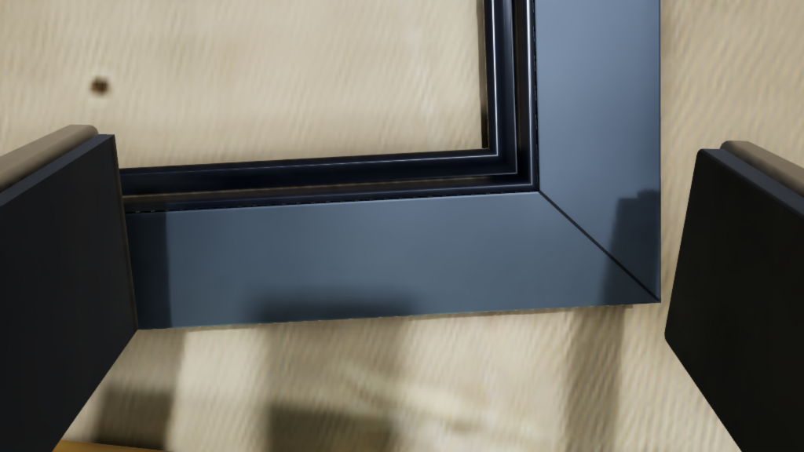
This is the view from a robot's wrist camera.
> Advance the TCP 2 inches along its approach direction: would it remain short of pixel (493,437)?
no
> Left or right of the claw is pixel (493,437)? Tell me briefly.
Relative to the end effector, pixel (493,437) falls on the right.
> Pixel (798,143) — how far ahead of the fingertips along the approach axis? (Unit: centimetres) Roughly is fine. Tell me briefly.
The along-axis distance from the fingertips to pixel (798,143) works out to 4 centimetres.
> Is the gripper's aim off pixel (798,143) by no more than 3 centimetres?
no
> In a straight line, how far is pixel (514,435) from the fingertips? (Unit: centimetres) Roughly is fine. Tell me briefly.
Measured from the fingertips, pixel (514,435) is 6 centimetres away.
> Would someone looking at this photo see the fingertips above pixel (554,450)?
Yes.
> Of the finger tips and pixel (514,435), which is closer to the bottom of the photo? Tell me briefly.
Pixel (514,435) is nearer the bottom of the photo than the finger tips.
